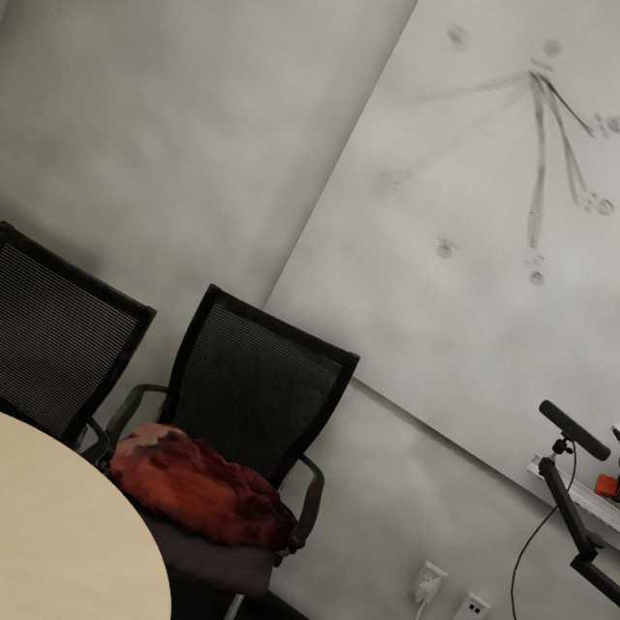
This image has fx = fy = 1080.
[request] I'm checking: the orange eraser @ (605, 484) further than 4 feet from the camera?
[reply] yes
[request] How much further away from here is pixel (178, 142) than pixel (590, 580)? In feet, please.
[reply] 3.9 feet
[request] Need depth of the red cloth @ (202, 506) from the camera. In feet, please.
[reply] 9.0 feet
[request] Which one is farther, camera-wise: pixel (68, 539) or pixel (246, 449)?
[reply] pixel (246, 449)
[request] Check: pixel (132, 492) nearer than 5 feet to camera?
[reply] no
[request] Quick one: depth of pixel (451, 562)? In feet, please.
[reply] 9.9 feet
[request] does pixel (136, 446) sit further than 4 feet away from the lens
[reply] yes
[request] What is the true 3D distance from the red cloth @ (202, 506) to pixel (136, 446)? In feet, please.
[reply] 0.8 feet
